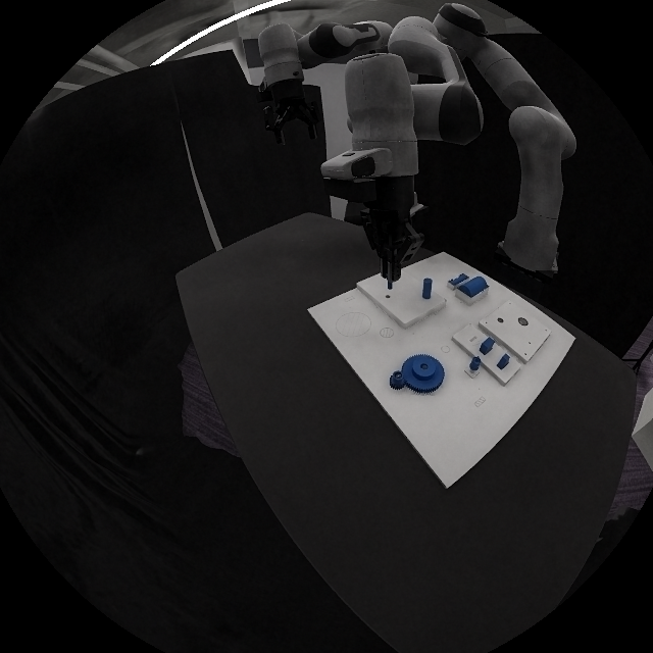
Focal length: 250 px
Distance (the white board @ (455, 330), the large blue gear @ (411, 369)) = 0.123 metres
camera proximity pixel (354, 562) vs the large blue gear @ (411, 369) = Pixel (354, 562)
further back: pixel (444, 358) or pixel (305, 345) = Pixel (305, 345)
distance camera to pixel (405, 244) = 0.315 metres
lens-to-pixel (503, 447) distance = 0.236 metres
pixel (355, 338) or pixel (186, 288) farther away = Pixel (186, 288)
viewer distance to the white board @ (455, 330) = 0.384 metres
